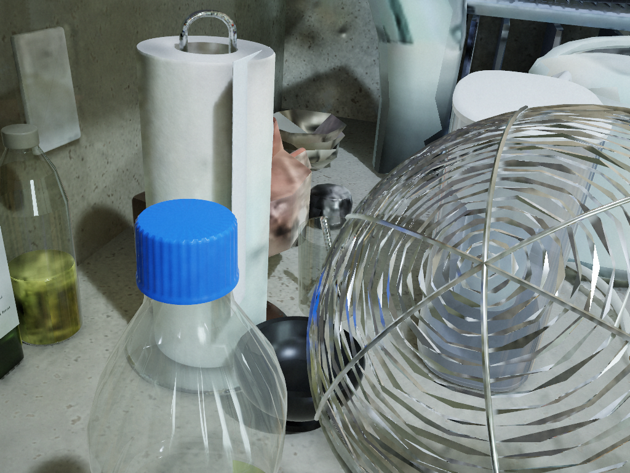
Query: Estimate how far from the lens pixel (88,191) is. Measure in cm. Digits only.
Result: 70.1
Query: Which one's nearer, pixel (281,360) or the wire strainer at (611,113)?
Result: wire strainer at (611,113)
Query: camera to the blue bottle cap at (206,259) distance pls
Measure in cm. Digits only.
Result: 21.3
Query: Which is further off, pixel (311,455) or pixel (332,330)?
Result: pixel (311,455)
Query: Along the viewing direction, how far away is pixel (141,9) in cm? Digits only.
Result: 73.7
